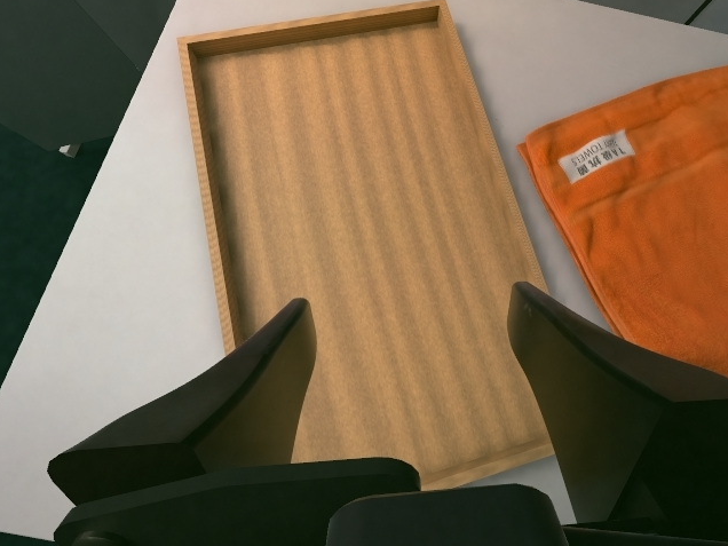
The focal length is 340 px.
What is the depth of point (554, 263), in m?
0.320
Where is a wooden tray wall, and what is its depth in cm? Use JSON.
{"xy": [384, 22], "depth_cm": 34.8}
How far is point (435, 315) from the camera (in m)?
0.294
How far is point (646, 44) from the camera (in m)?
0.387
